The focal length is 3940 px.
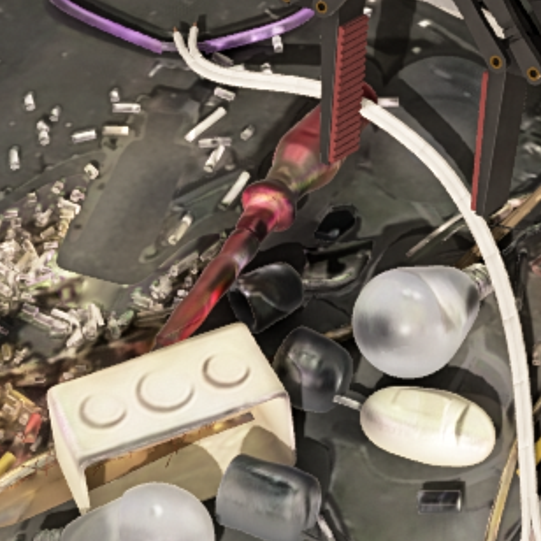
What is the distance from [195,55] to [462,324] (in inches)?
8.91

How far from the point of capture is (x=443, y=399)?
183.6 cm

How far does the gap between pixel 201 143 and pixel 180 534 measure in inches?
10.79

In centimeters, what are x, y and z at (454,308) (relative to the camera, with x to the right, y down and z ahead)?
(8.7, 1.8, 185.9)

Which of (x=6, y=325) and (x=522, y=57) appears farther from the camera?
(x=6, y=325)

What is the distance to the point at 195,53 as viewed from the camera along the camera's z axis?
6.547ft

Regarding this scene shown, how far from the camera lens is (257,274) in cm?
189.5

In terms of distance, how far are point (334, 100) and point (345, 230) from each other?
122 millimetres

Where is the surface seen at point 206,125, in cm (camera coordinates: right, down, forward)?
(-3.2, -7.3, 199.1)

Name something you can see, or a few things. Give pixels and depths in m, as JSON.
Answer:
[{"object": "dark grey lamp holder", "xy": [281, 490], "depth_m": 1.802}, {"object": "light bulb", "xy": [408, 332], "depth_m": 1.848}, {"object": "cream junction box", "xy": [160, 410], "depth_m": 1.808}]

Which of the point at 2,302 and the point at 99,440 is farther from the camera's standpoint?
the point at 2,302

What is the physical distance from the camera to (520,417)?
1846 millimetres

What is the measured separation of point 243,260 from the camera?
189.5cm

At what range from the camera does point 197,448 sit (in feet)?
6.110

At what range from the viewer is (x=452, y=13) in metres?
2.016

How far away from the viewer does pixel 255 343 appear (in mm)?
1832

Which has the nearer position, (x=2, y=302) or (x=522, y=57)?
(x=522, y=57)

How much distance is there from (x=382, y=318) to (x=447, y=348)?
0.035 metres
